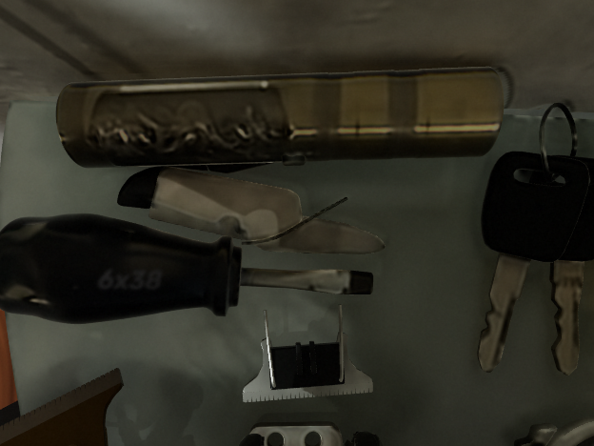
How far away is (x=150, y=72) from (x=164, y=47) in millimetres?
17

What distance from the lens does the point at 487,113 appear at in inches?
3.62

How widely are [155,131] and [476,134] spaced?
78mm

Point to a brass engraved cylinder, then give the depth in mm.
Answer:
[118, 109], 95 mm

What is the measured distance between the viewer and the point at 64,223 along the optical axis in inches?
3.64

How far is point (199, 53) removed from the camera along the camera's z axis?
0.096 meters

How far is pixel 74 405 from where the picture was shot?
10.0cm

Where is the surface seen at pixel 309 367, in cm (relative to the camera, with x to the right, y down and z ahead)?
(0.4, 4.0, 10.8)

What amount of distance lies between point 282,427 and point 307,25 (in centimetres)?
10.2

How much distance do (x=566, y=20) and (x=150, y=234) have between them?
10.1 cm

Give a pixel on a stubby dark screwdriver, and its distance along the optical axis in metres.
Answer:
(124,268), 0.091 metres

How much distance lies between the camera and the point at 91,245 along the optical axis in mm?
90

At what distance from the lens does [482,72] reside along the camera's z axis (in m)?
0.094

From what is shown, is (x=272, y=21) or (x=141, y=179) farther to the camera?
(x=141, y=179)

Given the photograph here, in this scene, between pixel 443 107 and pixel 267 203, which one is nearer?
pixel 443 107

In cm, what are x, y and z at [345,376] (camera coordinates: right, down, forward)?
(1.4, 4.4, 11.1)

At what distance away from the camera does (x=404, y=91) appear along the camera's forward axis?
0.093 meters

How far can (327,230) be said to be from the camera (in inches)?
4.48
